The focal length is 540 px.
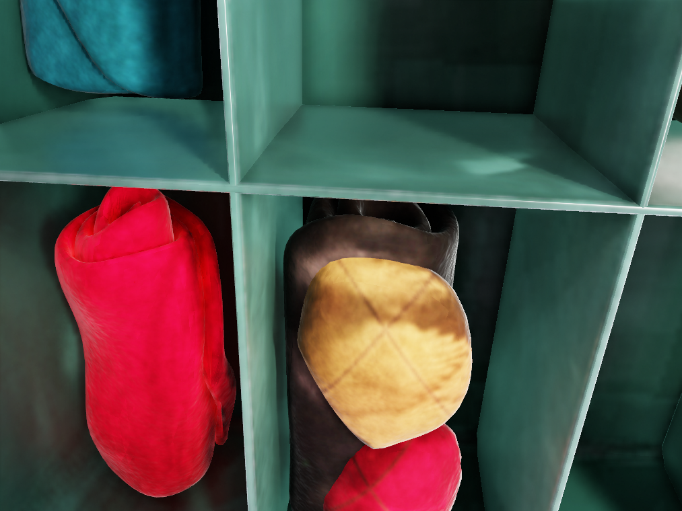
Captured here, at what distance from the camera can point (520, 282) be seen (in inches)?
5.39

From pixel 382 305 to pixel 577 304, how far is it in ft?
0.116

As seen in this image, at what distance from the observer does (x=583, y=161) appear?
0.097m

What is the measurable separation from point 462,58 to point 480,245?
50mm

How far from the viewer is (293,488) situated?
13.4 cm

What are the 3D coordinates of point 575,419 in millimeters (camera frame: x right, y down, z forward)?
(41, 29, 94)

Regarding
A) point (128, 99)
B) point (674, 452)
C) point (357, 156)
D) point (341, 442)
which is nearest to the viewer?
point (357, 156)

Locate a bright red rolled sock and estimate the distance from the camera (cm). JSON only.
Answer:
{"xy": [171, 407], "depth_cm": 12.4}

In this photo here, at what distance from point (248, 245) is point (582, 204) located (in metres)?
0.052

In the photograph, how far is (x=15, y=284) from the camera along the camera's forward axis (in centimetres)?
12.1

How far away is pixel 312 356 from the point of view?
0.335 feet

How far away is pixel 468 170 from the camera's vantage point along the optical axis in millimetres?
90

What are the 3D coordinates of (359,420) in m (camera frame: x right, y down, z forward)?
(0.004, 0.032, 0.105)

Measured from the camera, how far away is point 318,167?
3.52 inches

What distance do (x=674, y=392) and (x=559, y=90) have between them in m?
0.110

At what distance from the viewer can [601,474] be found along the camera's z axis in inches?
6.73

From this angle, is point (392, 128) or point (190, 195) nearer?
point (392, 128)

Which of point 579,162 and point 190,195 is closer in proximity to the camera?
point 579,162
